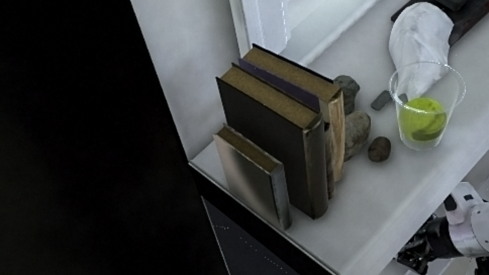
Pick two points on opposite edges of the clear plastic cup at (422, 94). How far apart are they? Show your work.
Physical size ≈ 12.1 cm
Edge pixels: (400, 136), (440, 63)
Apparent size = sqrt((440 - 400)^2 + (136 - 63)^2) = 83 px
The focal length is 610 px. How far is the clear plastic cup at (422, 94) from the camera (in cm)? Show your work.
Distance = focal length * physical size / apparent size = 610 * 12.1 / 83 = 88.9 cm
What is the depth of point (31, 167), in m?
0.746
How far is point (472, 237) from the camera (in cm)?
101.5
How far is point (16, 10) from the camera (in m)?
0.625
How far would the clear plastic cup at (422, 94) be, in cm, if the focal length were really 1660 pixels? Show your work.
Distance = focal length * physical size / apparent size = 1660 * 12.1 / 83 = 242.0 cm
